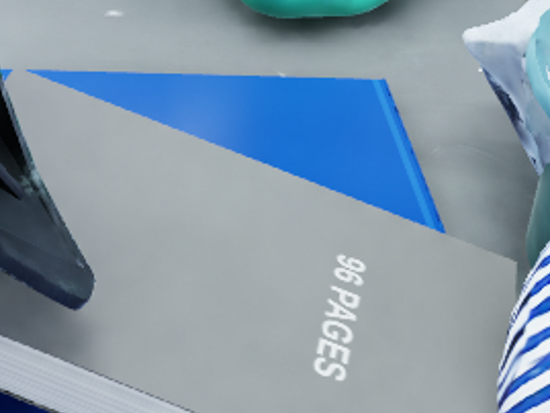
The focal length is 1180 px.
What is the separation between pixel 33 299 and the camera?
1.154 feet

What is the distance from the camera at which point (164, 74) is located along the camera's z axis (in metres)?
0.542

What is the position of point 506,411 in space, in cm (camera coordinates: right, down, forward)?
(7.1, 6.4, 38.0)

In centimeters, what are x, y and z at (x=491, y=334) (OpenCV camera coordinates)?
(7.3, 4.3, 41.4)

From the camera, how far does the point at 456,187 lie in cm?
53.3

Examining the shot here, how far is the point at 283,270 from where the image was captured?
401mm

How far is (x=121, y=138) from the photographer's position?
426 millimetres

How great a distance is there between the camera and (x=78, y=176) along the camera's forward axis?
1.318 feet

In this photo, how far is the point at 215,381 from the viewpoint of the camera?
353mm

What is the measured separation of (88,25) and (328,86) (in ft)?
0.398

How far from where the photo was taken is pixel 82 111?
430 mm

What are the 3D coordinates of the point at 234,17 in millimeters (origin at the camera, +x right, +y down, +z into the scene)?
(-21, -97, 604)

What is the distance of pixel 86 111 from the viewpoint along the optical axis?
16.97 inches
